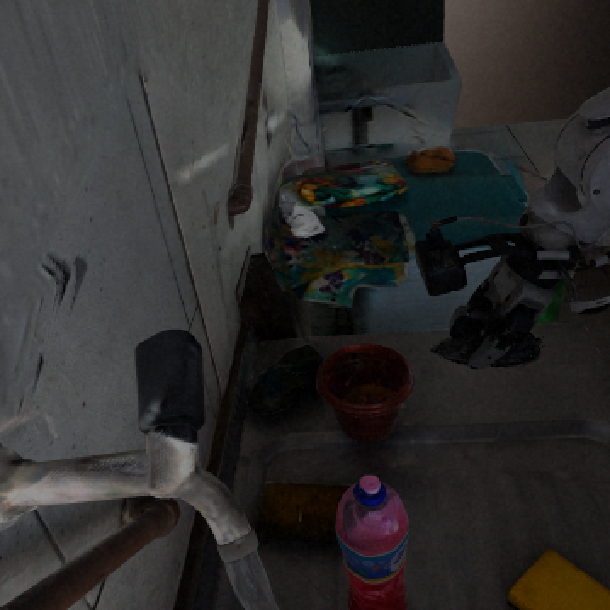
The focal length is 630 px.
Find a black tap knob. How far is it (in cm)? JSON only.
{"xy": [179, 395], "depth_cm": 24.4}
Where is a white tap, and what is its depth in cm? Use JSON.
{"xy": [158, 471], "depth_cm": 23.4}
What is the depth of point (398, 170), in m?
1.586
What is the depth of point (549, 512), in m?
0.746
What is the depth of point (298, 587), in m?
0.705
